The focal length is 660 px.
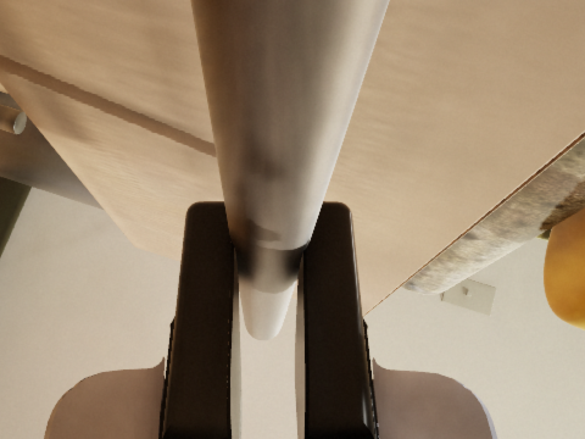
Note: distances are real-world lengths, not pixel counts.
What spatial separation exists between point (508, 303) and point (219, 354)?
1.554 meters

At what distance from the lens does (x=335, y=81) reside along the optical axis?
36 mm

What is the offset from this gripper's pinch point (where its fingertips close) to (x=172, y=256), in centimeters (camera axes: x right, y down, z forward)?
(-5.3, 1.3, 21.3)

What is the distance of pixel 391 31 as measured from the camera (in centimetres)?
8.7

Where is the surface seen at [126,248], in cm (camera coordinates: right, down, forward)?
(-38.6, 6.6, 152.0)

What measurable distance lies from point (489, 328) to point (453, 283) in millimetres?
1272

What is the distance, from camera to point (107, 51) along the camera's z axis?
0.119 meters

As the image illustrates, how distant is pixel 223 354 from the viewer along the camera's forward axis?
69 mm

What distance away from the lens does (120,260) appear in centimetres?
151.1

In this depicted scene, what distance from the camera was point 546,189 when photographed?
0.595 feet

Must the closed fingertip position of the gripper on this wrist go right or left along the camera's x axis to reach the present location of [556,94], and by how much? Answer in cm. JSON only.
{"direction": "right", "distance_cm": 3.9}

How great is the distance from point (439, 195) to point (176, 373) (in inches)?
3.27

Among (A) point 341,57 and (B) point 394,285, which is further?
(B) point 394,285

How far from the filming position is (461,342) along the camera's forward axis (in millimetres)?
1500

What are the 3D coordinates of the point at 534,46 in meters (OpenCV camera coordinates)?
(0.029, -0.021, 0.081)

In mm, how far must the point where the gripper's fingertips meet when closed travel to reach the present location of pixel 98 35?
51

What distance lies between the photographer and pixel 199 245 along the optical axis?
0.082m

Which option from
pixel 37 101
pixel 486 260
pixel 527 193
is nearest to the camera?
pixel 37 101

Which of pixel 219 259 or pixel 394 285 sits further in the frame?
pixel 394 285

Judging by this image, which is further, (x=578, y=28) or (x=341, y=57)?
(x=578, y=28)

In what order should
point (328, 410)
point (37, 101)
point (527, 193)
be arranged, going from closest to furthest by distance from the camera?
point (328, 410)
point (37, 101)
point (527, 193)

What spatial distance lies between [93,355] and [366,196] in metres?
1.413

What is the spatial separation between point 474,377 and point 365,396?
150.5 cm

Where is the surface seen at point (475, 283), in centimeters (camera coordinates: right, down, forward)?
(42.0, 14.7, 153.3)

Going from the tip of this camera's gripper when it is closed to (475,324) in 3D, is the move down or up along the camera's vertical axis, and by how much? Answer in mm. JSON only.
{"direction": "down", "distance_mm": 233}

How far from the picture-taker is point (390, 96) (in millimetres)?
104

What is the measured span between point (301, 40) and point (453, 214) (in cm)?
11.8
